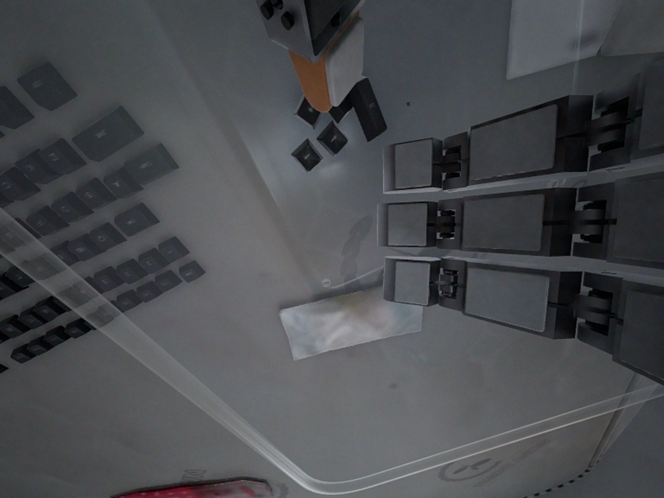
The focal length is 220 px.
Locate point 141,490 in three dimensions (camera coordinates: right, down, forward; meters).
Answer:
(-0.309, 0.392, 0.358)

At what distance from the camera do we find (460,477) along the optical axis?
20.52 inches

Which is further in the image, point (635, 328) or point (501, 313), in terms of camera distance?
point (501, 313)

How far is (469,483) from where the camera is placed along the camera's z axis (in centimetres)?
54.9

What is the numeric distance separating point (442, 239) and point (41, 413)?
1.523 ft

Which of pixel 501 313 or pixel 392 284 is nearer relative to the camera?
pixel 501 313

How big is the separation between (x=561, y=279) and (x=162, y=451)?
49.7cm

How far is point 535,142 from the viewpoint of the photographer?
0.099 m

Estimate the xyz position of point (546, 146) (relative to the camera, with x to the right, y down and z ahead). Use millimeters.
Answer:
(94, -45, 96)

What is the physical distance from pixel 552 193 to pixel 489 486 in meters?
0.863

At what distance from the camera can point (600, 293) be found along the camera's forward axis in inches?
3.70

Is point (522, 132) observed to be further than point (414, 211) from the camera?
No

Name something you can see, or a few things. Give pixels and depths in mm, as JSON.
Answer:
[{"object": "black keycap", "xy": [374, 128], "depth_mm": 145}]

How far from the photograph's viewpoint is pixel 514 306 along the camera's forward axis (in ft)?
0.352

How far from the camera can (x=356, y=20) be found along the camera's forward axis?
0.083 metres

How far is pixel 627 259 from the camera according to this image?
79 mm

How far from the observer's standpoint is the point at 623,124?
87 millimetres

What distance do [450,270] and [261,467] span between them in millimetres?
474
